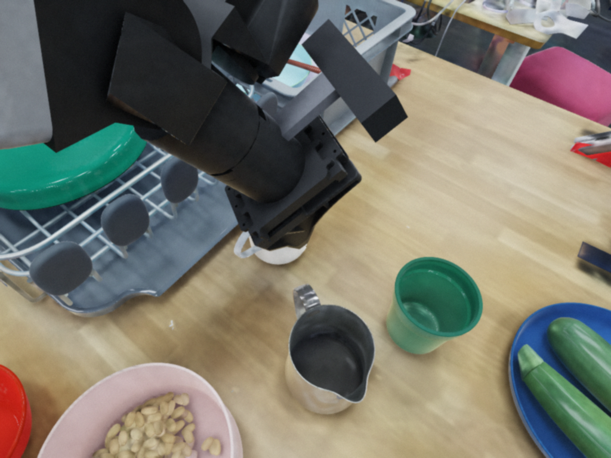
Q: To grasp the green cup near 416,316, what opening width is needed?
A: 9.3 cm
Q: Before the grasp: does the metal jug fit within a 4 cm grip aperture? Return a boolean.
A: false
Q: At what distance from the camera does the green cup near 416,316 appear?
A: 39.2 cm
